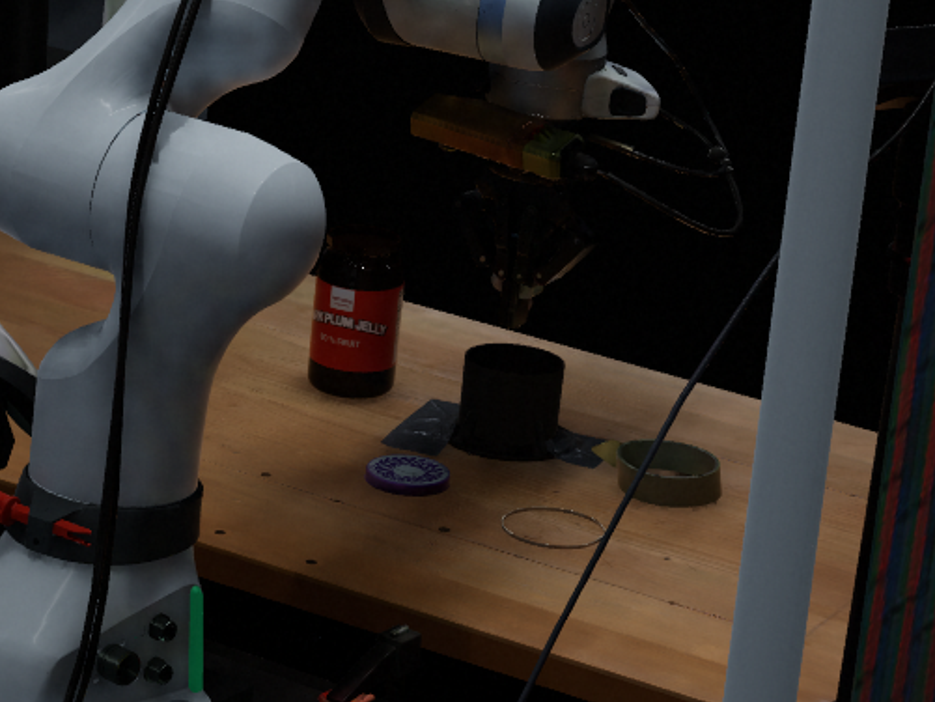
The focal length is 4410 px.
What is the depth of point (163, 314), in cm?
275.5
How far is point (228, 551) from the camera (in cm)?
322.4
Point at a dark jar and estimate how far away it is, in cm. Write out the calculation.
Pixel: (342, 342)
Edge pixels: (349, 399), (365, 226)
Size in pixels = √((365 − 349)² + (399 − 226)²) = 174 px
Actual size ≈ 14.2 cm
Distance from the camera = focal length × actual size / size in pixels = 4410 × 14.2 / 174 = 359.9 cm
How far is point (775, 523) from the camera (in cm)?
176.5
